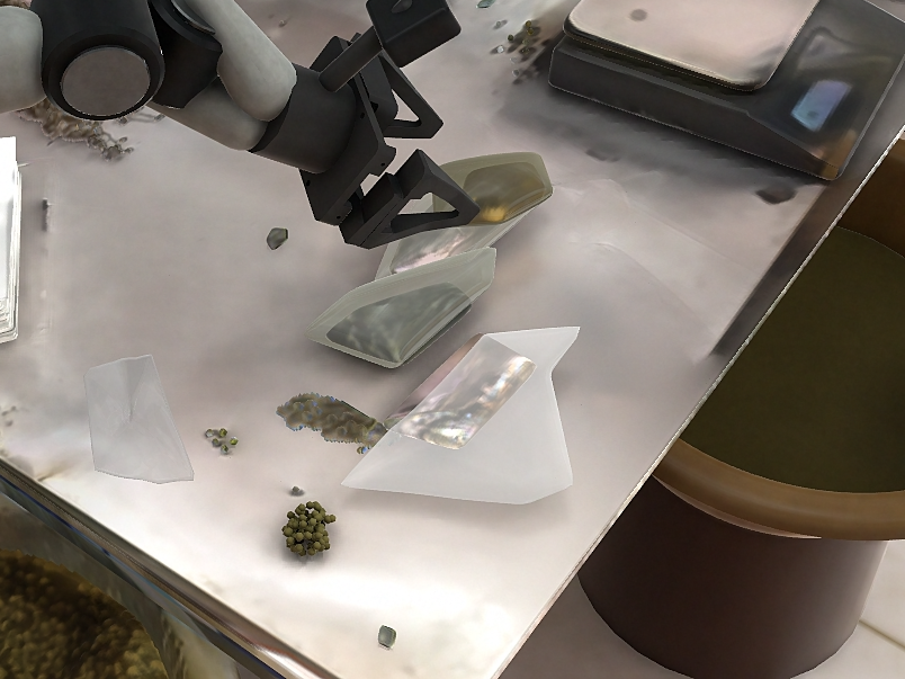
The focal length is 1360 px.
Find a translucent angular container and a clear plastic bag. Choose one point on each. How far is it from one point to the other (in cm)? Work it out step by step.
Translucent angular container: at (401, 323), depth ≈ 83.2 cm
Clear plastic bag: at (157, 449), depth ≈ 80.7 cm
Gap in the image plane ≈ 16.4 cm
Depth gap = 83.2 - 80.7 = 2.5 cm
Total distance = sqrt(gap in the image plane^2 + depth gap^2) = sqrt(16.4^2 + 2.5^2) = 16.6 cm
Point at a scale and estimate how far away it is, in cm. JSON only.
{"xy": [856, 74], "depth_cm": 97.9}
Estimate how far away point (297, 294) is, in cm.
89.3
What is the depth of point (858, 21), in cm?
100.8
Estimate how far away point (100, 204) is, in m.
0.951
